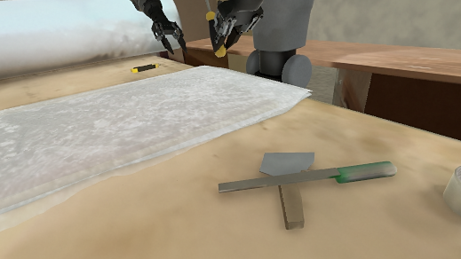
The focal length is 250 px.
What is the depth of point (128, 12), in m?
1.353
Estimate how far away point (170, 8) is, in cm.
147.8
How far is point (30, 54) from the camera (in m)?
1.164
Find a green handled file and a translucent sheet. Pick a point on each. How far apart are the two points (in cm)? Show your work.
Green handled file: pixel (370, 174), depth ≈ 39.8 cm
Translucent sheet: pixel (25, 164), depth ≈ 45.1 cm
Difference in the image plane ≈ 60.7 cm
Depth difference = 45.1 - 39.8 = 5.3 cm
Distance = √(difference in the image plane² + depth difference²) = √(60.7² + 5.3²) = 60.9 cm
